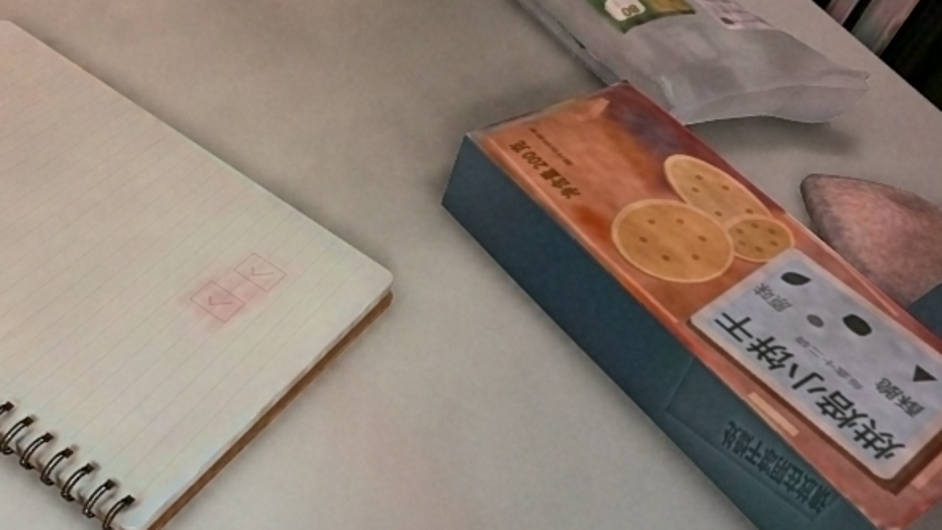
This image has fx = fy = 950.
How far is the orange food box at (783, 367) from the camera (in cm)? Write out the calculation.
Actual span ≈ 20.3 cm
Endpoints: (531, 111), (925, 512)
Apparent span = sqrt((925 - 531)^2 + (512 - 111)^2) = 562 px
Distance = focal length * actual span / apparent span = 950 * 20.3 / 562 = 34.3 cm
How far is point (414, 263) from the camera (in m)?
0.379
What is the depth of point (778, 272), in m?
0.355
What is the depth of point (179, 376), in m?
0.312
